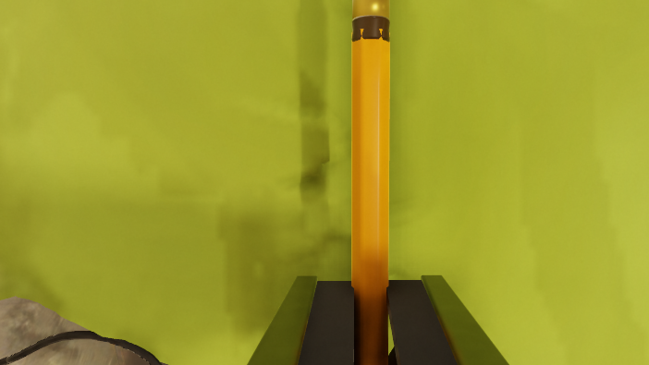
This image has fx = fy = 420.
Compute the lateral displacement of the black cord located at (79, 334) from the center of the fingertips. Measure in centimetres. 7.5 centimetres to the left.
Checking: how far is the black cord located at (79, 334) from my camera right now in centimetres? Approximately 11.0 centimetres.
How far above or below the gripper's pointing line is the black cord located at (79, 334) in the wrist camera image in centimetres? 1.3 centimetres down.
